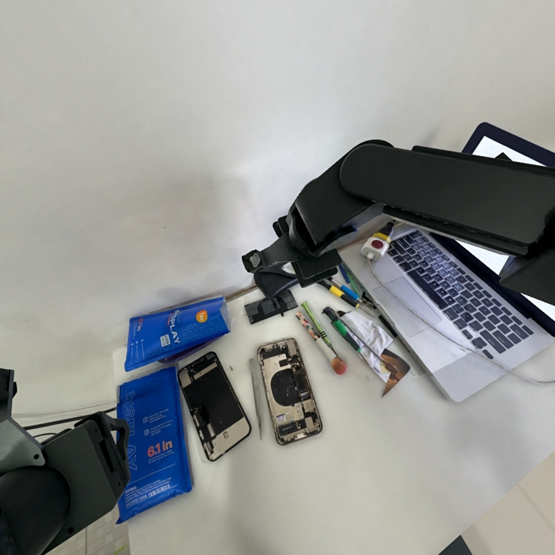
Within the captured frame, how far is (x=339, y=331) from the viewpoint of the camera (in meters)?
0.413

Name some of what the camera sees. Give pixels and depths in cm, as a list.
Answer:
- phone housing (292, 414): 35.2 cm
- black phone battery (254, 316): 44.2 cm
- phone display assembly (214, 433): 34.1 cm
- black phone logic board (299, 371): 38.3 cm
- blue screen package (149, 334): 35.9 cm

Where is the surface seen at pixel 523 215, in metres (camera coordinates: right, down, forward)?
(0.160, -0.040, 0.146)

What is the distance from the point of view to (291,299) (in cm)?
45.9

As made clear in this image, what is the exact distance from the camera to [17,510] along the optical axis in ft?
0.432

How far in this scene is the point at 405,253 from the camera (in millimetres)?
495

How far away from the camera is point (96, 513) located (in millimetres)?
164

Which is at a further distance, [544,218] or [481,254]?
[481,254]

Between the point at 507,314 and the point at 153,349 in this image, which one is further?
the point at 507,314

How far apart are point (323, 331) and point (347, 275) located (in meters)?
0.142

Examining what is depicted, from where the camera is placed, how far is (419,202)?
0.584 feet

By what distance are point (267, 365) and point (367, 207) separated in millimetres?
303

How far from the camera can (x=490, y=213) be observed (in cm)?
15.5

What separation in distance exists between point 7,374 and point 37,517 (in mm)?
104

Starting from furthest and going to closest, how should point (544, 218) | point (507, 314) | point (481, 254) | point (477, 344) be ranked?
point (481, 254) → point (507, 314) → point (477, 344) → point (544, 218)

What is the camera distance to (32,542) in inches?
5.18

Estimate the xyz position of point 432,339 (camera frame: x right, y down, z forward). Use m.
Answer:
(0.269, 0.107, 0.392)

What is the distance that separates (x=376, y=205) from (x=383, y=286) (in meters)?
0.253
